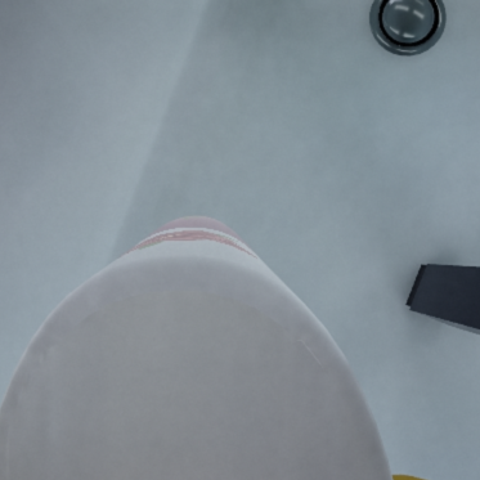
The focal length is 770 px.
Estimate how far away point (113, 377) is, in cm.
6.2
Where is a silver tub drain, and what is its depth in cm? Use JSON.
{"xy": [408, 16], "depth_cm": 65.7}
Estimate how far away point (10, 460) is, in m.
0.06
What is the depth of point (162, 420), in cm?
6.2
